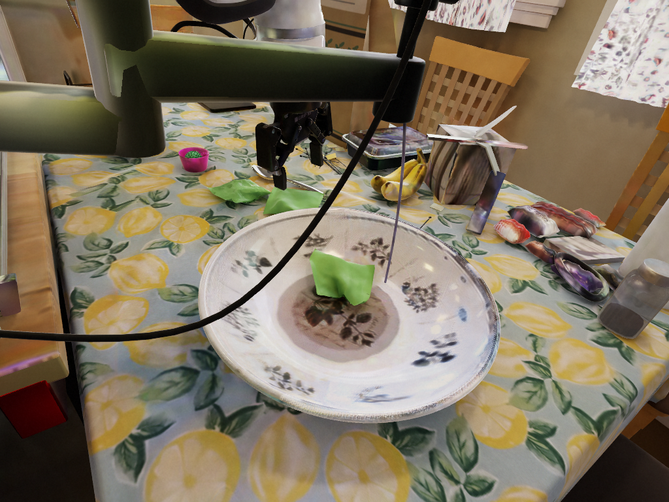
Camera-to-glass jar at column 632, row 310 range?
19 inches.
Can you tell how far the point at column 274, row 423 is from the camera?
I'd estimate 14 inches.
Estimate the true distance between the point at column 411, row 156 and the glass jar at column 632, row 310.
Roughly 21 inches in a straight line.
Which of these two is further from the camera: the point at column 167, row 16, the purple sweet packet at column 588, row 284?
the point at column 167, row 16
